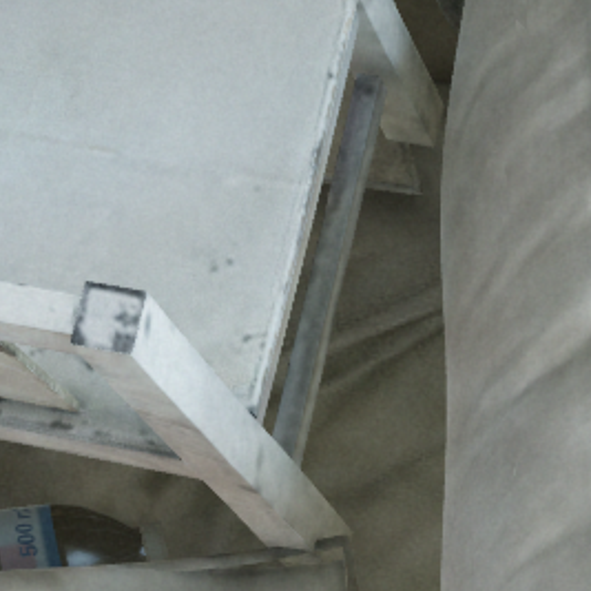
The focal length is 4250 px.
Q: Tell me the distance from the viewpoint to the spot at pixel [282, 415].
A: Roughly 2.28 meters from the viewpoint.
Q: Tell me the distance from the viewpoint to the white chair at pixel [156, 195].
A: Roughly 2.17 meters from the viewpoint.
Q: Tell me the distance from the viewpoint to the spot at pixel [523, 337].
A: Roughly 2.06 meters from the viewpoint.
Q: Tell me the distance from the viewpoint to the spot at pixel [501, 368].
A: Roughly 2.07 meters from the viewpoint.
Q: Tell me the distance from the viewpoint to the spot at pixel [328, 171].
A: Roughly 2.61 meters from the viewpoint.
Q: Tell me the distance from the viewpoint to the spot at pixel [129, 282].
A: Roughly 2.16 meters from the viewpoint.
Q: Quick one: depth of the spot at pixel [412, 324]?
A: Roughly 2.54 meters from the viewpoint.
